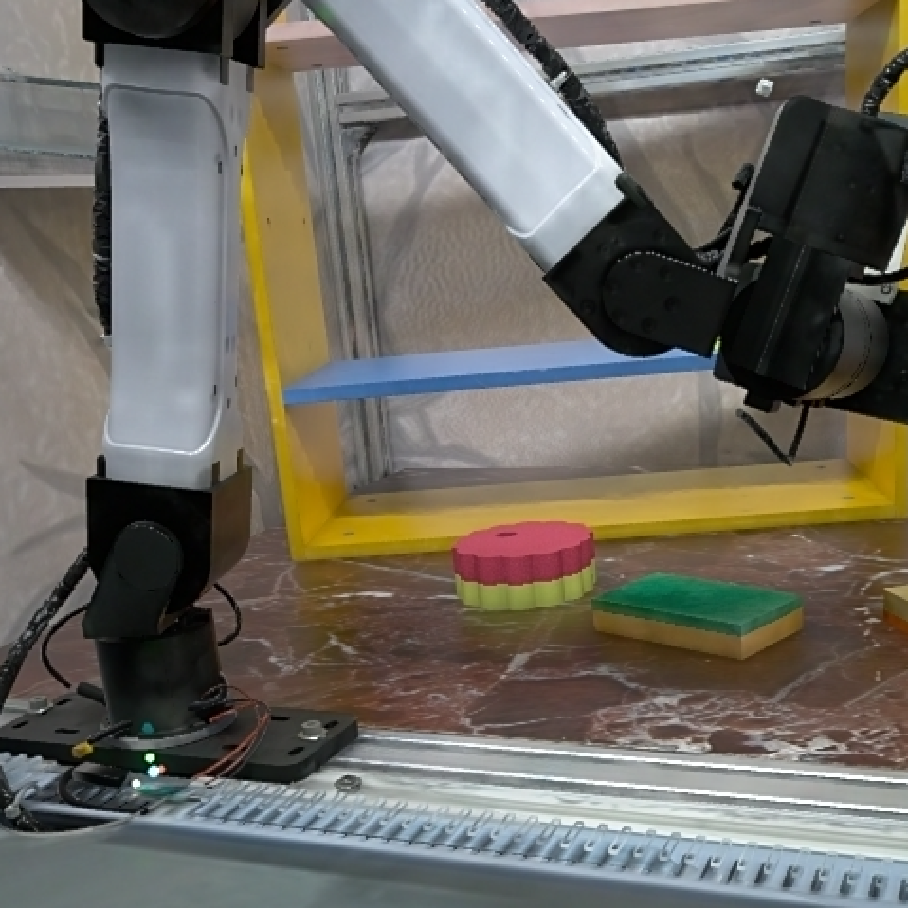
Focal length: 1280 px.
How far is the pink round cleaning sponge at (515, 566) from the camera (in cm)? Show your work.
Real span ≈ 10.2 cm
Edge pixels: (455, 574), (595, 556)
Span in pixels = sqrt((595 - 455)^2 + (574 - 556)^2) = 141 px
Distance = focal length * real span / span in pixels = 1280 * 10.2 / 141 = 92.6 cm
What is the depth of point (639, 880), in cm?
51.4
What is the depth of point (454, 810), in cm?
59.0
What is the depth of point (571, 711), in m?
0.700
